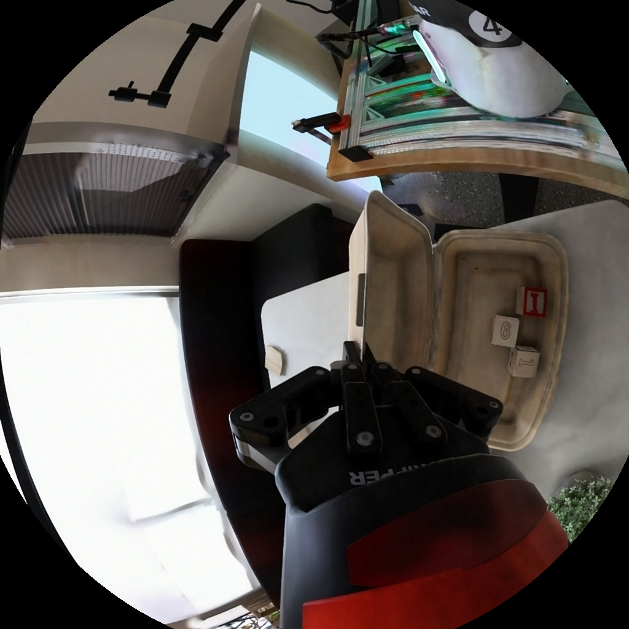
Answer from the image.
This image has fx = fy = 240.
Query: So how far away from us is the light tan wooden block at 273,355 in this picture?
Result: Roughly 55.6 cm
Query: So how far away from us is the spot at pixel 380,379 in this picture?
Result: Roughly 11.4 cm
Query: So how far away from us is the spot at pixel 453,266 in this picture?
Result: Roughly 25.3 cm
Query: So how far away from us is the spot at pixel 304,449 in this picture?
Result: Roughly 7.2 cm
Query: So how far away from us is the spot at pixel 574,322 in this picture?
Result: Roughly 15.4 cm
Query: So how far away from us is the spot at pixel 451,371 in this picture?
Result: Roughly 26.7 cm
